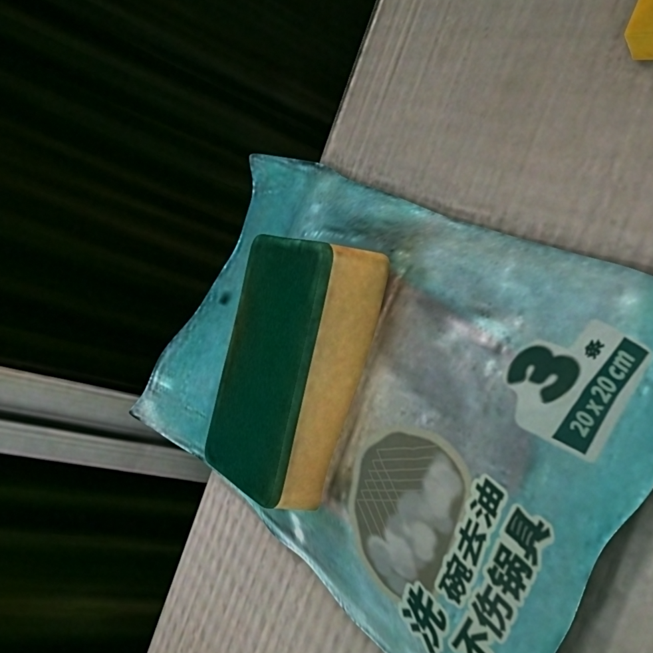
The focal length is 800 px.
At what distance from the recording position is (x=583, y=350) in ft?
0.85

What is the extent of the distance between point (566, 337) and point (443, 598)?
0.314 ft

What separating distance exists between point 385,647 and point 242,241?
23.5 cm

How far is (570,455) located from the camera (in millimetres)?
251

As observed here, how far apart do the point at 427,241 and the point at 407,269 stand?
18 mm

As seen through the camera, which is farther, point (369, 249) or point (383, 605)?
point (369, 249)

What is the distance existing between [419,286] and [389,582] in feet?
0.37

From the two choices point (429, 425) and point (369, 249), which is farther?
point (369, 249)

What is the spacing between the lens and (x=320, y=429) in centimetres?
31.8

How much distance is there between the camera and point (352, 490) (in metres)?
0.31

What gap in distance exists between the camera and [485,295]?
0.30 metres

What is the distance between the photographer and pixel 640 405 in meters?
0.24

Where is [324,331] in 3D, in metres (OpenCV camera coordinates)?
(-0.001, 0.002, 0.309)

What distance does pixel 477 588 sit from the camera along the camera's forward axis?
260 millimetres

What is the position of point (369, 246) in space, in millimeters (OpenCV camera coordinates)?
(19, -35, 351)

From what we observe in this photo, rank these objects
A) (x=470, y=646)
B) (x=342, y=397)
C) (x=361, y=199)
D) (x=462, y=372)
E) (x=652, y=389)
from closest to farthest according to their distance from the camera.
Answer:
(x=652, y=389) < (x=470, y=646) < (x=462, y=372) < (x=342, y=397) < (x=361, y=199)

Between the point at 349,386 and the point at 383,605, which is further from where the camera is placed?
the point at 349,386

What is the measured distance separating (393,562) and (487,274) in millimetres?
112

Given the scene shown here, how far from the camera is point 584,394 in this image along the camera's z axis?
254mm

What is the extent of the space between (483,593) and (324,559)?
0.09 metres

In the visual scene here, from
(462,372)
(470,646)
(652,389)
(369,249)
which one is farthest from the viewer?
(369,249)

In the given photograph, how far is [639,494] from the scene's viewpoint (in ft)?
0.78

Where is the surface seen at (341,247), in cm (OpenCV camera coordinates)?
(0.6, -3.1, 31.0)
